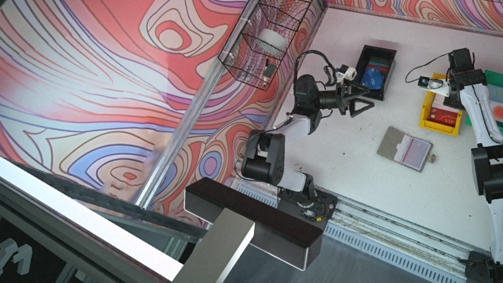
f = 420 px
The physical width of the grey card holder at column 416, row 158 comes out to 10 cm.
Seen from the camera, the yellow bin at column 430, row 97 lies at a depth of 137 cm.
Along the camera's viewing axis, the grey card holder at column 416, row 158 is 133 cm out.
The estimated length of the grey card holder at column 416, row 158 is 18 cm.
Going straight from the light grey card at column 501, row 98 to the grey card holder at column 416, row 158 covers 33 cm.
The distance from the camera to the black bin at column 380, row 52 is 150 cm.
